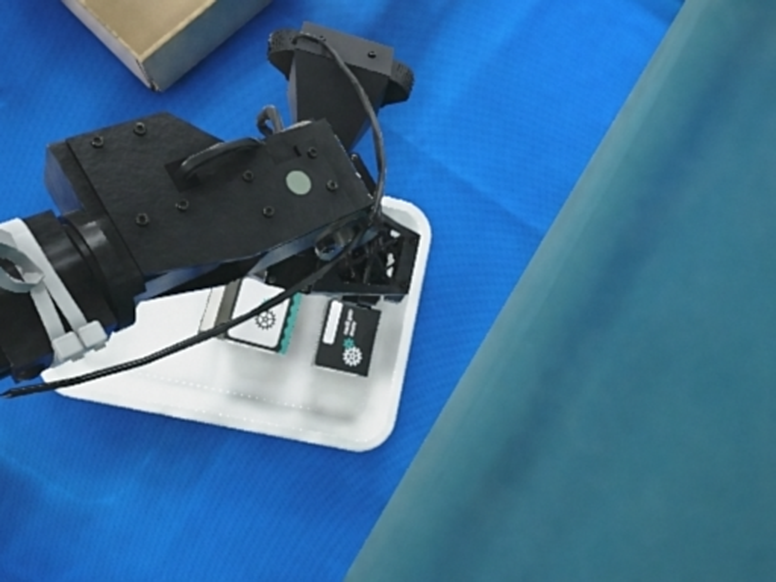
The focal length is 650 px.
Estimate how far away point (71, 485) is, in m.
0.545
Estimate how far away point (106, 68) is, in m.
0.595
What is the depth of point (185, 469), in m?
0.562
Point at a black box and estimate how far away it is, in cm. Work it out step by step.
Location: (338, 349)
Edges: (318, 332), (374, 344)
Size in the image = √((374 - 318)² + (344 - 332)²) = 57 px
True size ≈ 4.8 cm
Distance from the camera = focal length · true size / size in the image = 650 · 4.8 / 57 = 54.7 cm
